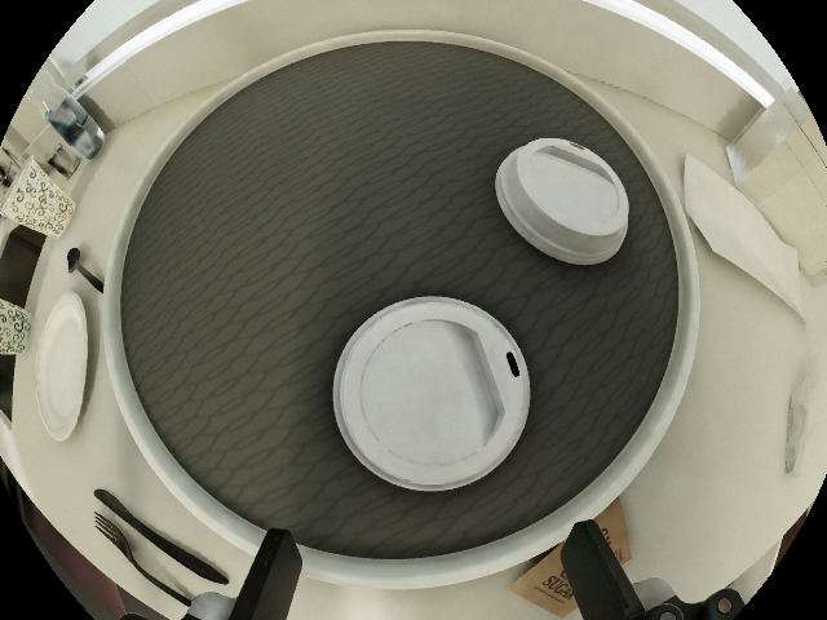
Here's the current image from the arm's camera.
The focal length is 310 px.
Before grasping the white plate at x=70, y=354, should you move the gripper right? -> nope
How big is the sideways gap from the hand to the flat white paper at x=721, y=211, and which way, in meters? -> right by 0.333 meters
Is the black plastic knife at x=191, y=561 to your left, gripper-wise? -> yep
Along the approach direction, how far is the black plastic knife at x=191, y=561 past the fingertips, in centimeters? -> 1.1 centimeters
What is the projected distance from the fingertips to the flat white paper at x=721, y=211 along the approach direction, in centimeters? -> 15.5 centimeters
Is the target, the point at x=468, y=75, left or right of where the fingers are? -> right
